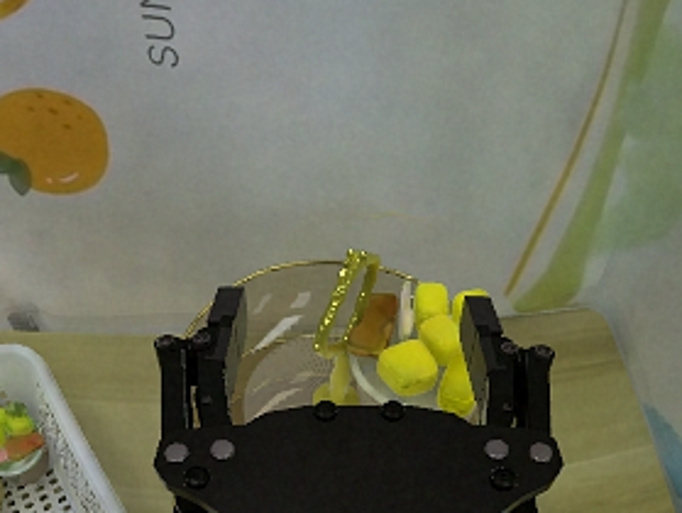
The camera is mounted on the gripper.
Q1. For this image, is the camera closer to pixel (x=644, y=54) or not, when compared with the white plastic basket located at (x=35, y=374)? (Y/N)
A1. Y

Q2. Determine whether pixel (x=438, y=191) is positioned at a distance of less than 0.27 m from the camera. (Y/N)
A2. N

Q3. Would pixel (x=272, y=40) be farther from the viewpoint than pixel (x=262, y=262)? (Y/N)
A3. N

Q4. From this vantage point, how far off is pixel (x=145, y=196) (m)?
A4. About 0.410 m

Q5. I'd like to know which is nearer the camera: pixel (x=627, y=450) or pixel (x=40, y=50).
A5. Pixel (x=40, y=50)

